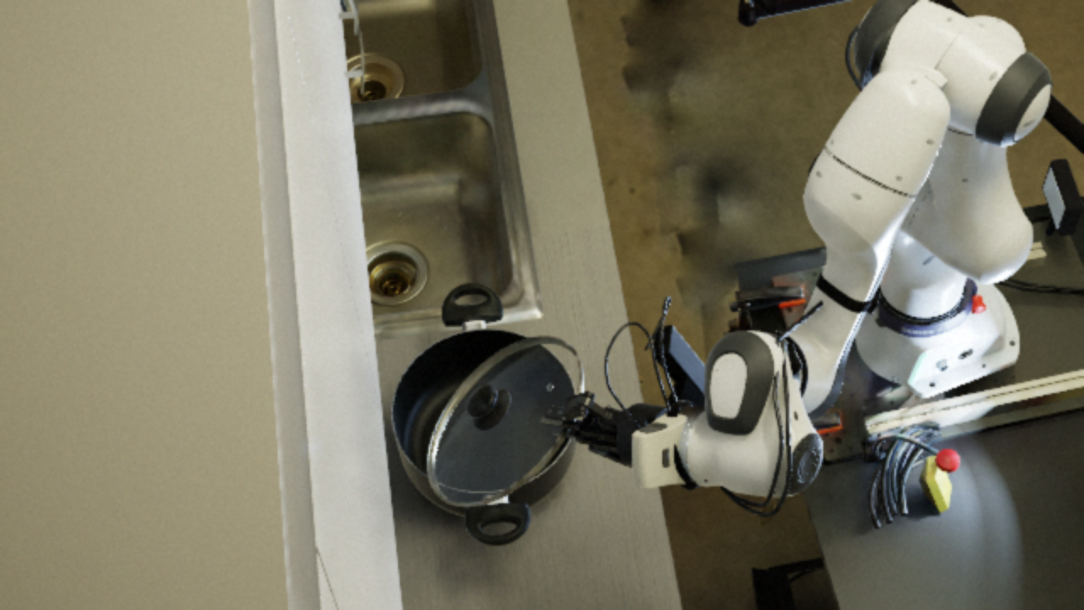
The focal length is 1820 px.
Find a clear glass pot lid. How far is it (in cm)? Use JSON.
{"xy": [458, 449], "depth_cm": 225.4}
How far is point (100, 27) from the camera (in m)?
1.26
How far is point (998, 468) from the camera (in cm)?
251.2
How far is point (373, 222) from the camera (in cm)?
288.9
